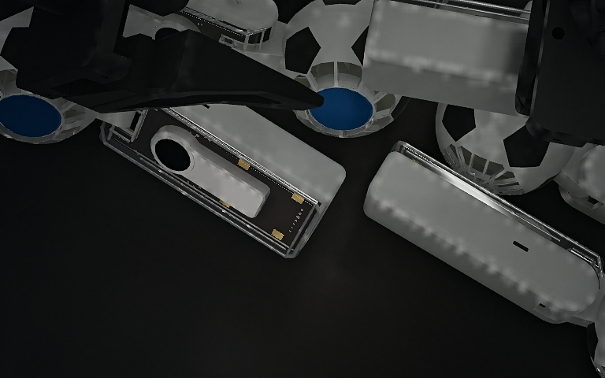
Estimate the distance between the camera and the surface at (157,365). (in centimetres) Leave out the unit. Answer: 65.2
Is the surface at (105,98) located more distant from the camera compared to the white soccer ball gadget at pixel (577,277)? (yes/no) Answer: No
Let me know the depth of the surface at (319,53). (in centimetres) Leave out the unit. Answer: 62.5
